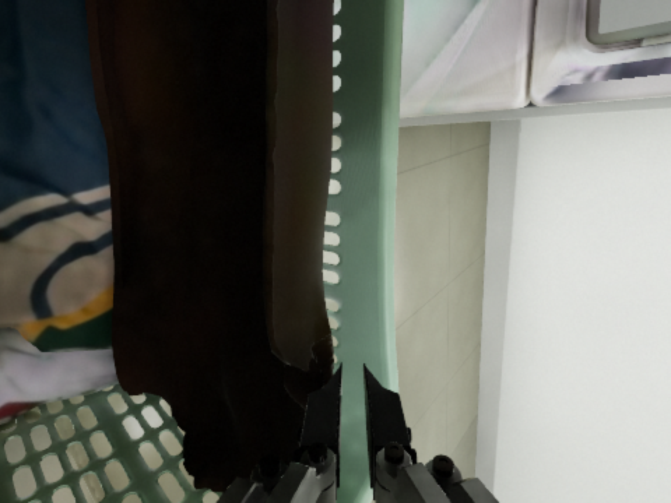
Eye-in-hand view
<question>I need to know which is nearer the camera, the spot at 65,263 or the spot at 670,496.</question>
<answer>spot at 65,263</answer>
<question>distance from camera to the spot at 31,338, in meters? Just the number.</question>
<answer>0.284</answer>
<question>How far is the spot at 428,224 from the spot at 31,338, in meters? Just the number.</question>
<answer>0.812</answer>
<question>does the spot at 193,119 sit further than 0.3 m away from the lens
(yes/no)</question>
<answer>No.</answer>
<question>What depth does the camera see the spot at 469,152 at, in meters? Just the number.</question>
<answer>1.029</answer>
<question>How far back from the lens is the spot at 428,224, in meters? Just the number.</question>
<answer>0.923</answer>
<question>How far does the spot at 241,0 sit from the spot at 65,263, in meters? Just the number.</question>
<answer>0.247</answer>
